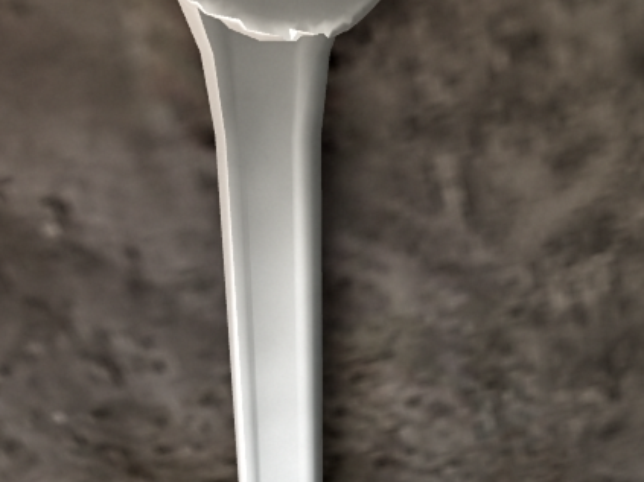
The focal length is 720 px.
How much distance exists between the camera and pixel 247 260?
0.12 meters

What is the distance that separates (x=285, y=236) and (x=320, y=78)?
0.083ft

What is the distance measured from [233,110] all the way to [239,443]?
6.2 centimetres

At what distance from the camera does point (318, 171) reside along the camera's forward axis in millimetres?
113

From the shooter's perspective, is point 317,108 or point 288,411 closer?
point 317,108

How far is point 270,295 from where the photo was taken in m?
0.12

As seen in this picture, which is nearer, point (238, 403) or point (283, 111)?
point (283, 111)

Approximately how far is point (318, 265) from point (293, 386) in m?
0.03

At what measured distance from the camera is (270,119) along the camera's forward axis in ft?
0.36

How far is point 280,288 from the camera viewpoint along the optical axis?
12.0 cm

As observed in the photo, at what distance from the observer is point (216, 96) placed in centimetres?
10.8

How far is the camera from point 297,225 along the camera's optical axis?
115 millimetres

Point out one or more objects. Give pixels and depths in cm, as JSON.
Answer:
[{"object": "silver open end wrench", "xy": [270, 76], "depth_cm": 10.7}]

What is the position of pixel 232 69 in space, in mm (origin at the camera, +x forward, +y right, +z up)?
(106, -13, 24)

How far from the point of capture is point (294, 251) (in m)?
0.12

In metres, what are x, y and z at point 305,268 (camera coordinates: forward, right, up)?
(0.118, -0.003, -0.005)
